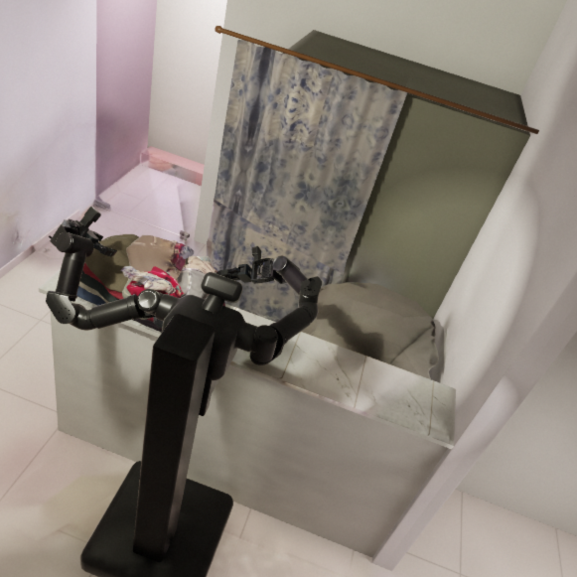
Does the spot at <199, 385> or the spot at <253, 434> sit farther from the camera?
the spot at <253, 434>
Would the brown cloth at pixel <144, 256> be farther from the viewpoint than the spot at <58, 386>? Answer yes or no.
no
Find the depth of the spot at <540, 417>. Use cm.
about 294 cm
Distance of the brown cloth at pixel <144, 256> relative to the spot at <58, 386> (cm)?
about 105 cm
